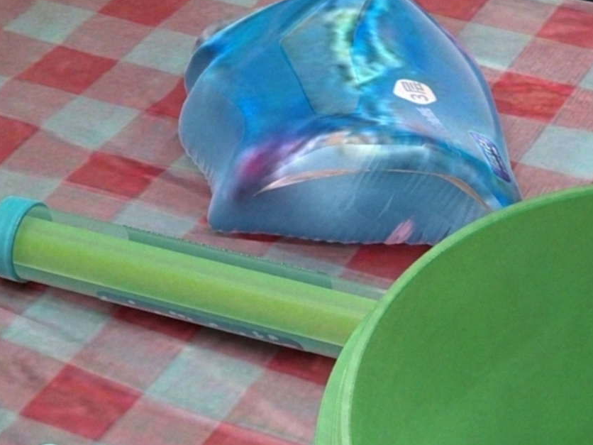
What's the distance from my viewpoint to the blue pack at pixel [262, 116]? About 687 millimetres
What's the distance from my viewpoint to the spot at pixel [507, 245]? About 422 millimetres
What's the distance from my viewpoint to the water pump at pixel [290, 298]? About 619 millimetres
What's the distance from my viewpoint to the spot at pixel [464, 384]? About 441 millimetres
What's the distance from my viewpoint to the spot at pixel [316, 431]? About 387 millimetres
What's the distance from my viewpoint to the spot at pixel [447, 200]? About 666 millimetres
